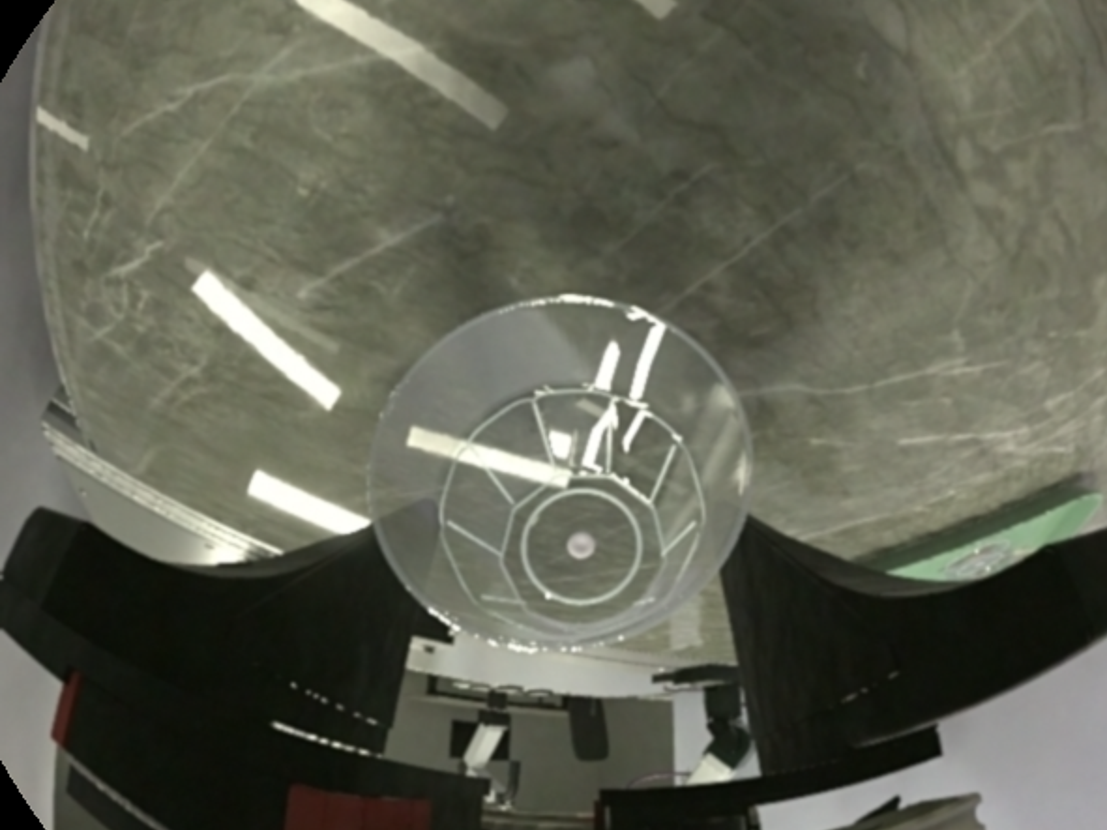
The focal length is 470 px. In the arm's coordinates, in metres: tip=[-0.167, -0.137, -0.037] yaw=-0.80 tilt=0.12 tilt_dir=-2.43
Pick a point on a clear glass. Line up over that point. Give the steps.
Clear glass: at (641, 488)
Spot straight below the gripper: (573, 415)
Error right in the picture: about 0.024 m
Error up in the picture: about -0.030 m
Picture right, in the arm's axes = (cos(yaw), sin(yaw)) = (cos(-0.80), sin(-0.80)) = (0.697, -0.717)
Picture up, in the arm's axes = (-sin(yaw), cos(yaw)) = (0.717, 0.697)
Move = error right * picture right + error up * picture up = 0.024 * (0.697, -0.717) + (-0.030) * (0.717, 0.697) = (-0.005, -0.038) m
Goal = tip + move = (-0.167, -0.137) + (-0.005, -0.038) = (-0.172, -0.175) m
Distance to move = sqrt((-0.005)^2 + (-0.038)^2) = 0.038 m
Already lined up (within 0.02 m)? 0.038 >= 0.02, so no
